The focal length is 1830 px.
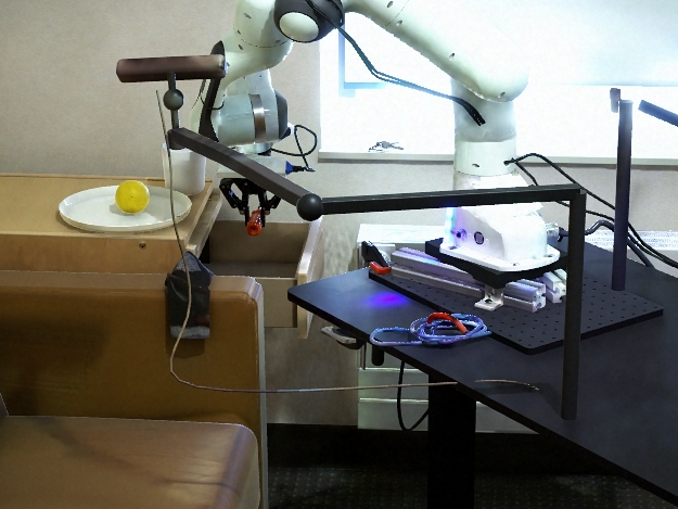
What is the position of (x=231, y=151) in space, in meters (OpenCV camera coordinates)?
(-0.160, -0.154, 2.730)

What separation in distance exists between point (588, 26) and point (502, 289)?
4.122 ft

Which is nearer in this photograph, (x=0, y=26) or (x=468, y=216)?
(x=468, y=216)

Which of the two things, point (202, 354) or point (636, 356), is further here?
point (202, 354)

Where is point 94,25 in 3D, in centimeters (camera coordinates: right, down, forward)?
(-52.0, -48.8, 390.0)

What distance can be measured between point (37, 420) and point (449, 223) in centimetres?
86.3

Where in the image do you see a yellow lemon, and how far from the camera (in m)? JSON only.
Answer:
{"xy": [137, 199], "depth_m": 3.614}

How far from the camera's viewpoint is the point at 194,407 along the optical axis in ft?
11.263

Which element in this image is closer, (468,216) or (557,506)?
(468,216)

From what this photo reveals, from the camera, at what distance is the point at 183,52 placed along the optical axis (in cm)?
390.5

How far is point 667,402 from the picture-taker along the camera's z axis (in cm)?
279.1

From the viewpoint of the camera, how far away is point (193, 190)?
376.7cm

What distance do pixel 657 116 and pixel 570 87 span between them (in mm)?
1193

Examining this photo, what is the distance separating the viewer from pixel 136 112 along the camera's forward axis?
12.982ft

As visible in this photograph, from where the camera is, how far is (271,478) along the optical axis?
4.155 meters

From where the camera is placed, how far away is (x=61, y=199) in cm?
376.0

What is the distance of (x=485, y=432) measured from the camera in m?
4.009

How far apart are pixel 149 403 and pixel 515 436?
3.414 ft
